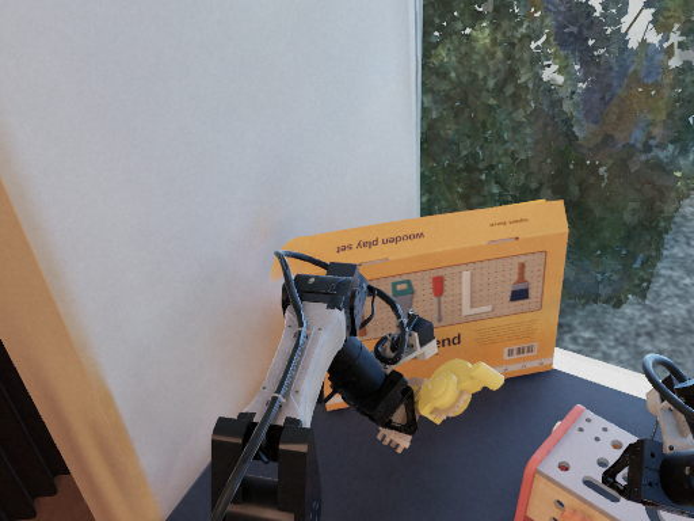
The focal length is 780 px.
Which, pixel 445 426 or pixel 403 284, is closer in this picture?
pixel 403 284

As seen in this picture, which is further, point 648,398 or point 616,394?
point 616,394

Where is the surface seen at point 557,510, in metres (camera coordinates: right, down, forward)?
(0.271, 0.322, 1.011)

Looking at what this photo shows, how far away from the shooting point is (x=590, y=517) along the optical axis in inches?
38.37

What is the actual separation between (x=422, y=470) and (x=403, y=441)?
193 mm

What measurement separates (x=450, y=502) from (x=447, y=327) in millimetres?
259

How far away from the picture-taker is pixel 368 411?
3.131ft

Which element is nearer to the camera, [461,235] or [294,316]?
[294,316]

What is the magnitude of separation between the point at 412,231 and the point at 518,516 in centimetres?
41.2

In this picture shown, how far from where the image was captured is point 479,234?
111.1 centimetres

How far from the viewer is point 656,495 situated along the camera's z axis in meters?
0.822

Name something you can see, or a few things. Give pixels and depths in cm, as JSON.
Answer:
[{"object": "yellow beige toy", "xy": [431, 394], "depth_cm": 98.7}]

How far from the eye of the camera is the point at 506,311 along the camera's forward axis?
1.214m

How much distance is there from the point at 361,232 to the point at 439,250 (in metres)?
0.119

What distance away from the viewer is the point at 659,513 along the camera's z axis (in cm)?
94.6

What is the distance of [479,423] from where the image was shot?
1252mm

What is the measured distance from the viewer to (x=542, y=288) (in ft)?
3.912

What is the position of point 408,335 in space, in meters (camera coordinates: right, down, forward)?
(0.079, 0.097, 1.007)
